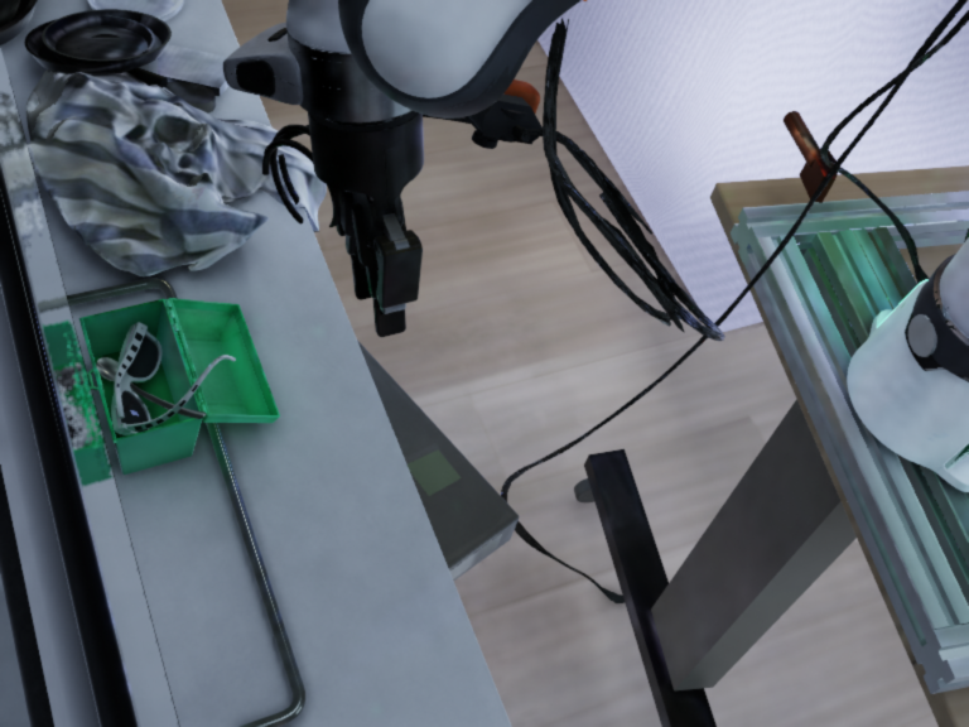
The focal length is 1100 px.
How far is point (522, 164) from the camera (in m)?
2.12
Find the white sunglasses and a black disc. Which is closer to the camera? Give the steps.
White sunglasses: at (134, 357), depth ≈ 102.2 cm
Black disc: at (117, 37), depth ≈ 127.4 cm
Depths: 102.2 < 127.4
Answer: white sunglasses
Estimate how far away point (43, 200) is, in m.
1.16
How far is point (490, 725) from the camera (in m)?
0.92
